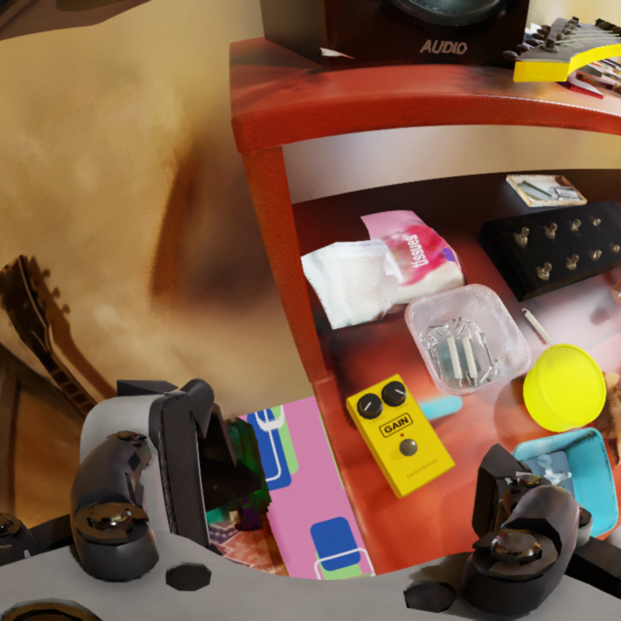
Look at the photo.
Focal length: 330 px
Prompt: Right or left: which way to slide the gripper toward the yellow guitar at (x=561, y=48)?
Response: Right.

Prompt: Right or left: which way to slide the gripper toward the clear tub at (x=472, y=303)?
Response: Right.

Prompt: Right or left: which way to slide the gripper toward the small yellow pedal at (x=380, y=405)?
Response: Right.

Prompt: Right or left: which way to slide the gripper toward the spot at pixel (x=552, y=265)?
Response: Right.

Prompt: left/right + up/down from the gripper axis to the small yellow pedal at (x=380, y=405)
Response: Right 2.5 cm and down 1.3 cm.

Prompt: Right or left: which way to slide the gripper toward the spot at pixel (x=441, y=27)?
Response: Right.

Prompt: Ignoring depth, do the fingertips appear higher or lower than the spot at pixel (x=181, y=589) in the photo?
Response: Higher.

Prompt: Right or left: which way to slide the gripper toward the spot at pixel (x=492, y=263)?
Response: Right.

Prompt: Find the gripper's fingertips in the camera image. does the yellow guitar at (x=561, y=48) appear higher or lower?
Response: Higher.

